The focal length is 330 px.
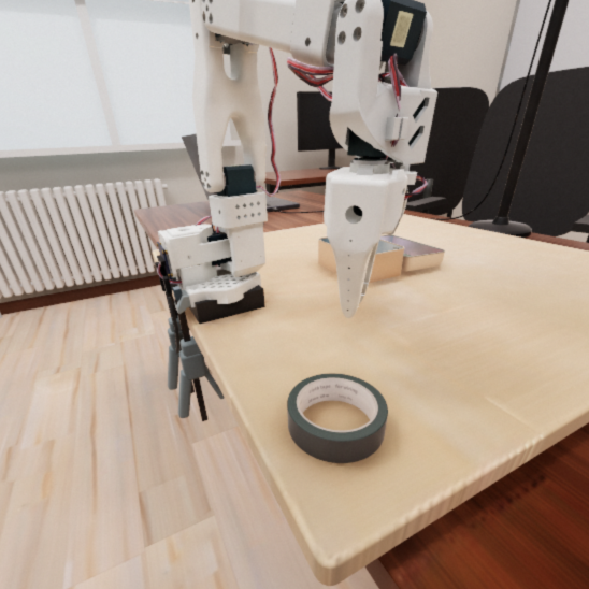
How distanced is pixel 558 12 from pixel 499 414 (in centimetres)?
70.8

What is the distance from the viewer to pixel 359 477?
0.575 feet

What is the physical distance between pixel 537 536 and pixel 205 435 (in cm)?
117.3

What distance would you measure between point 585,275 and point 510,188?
0.321 m

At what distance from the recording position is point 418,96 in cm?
20.0

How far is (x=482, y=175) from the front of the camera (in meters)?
1.515

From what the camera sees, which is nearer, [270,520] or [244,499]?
[270,520]

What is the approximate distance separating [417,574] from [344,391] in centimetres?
10.7

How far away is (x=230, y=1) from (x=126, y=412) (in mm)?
1413

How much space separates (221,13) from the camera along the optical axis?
241mm

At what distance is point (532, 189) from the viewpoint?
1.388 metres

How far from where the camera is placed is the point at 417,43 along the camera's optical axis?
7.68 inches

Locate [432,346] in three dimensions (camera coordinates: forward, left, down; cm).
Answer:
(29.8, -12.4, 5.0)

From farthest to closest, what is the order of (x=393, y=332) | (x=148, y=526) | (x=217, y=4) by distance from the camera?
(x=148, y=526)
(x=393, y=332)
(x=217, y=4)

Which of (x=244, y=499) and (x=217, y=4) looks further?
(x=244, y=499)

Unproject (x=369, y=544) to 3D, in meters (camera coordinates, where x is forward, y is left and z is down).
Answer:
(0.143, -0.035, 0.118)

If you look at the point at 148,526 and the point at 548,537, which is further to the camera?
the point at 148,526

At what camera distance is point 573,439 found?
22.3 centimetres

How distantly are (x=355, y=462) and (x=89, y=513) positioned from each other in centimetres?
110.9

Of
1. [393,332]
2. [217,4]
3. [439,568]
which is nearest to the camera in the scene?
[439,568]

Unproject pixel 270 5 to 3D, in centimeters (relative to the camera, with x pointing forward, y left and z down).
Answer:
(21.2, 1.5, -16.4)

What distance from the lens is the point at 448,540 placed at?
0.531ft

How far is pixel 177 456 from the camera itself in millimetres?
1077
